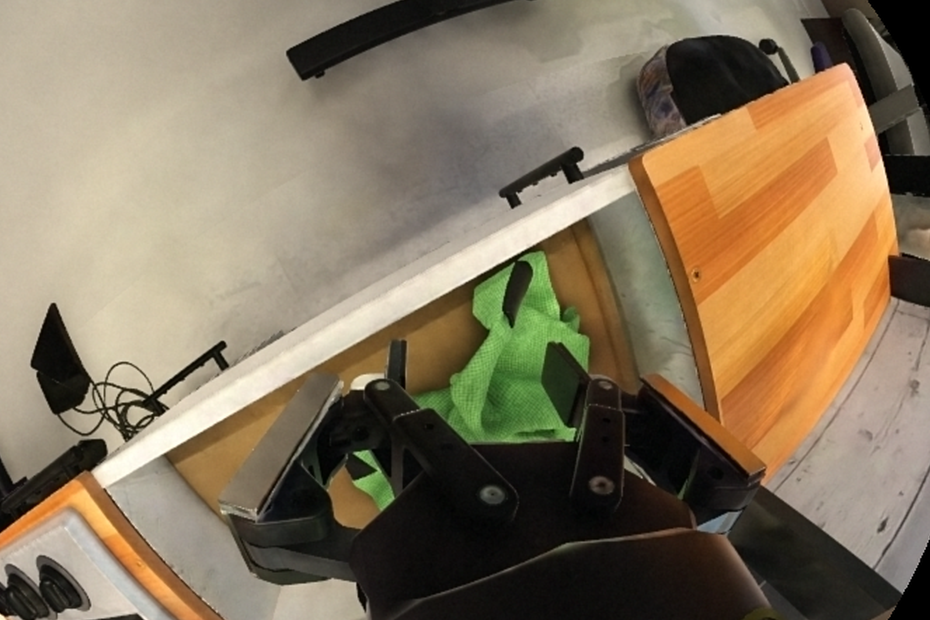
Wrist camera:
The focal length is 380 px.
### What's the approach distance from the fingertips to the spot at pixel <421, 310>? Tell me briefly.
5.3cm.

### gripper to the spot at pixel <530, 327>: go left or go right? Tell me briefly.
Should be right.

### How far must the arm move sideways so the gripper is aligned with the spot at pixel <421, 310>? Tell me briefly.
Maybe 2.4cm to the left.

### What's the hand-relative offset to the spot at pixel <638, 215>? Tell me briefly.
Approximately 8.1cm to the right, 6.6cm up and 1.2cm forward.

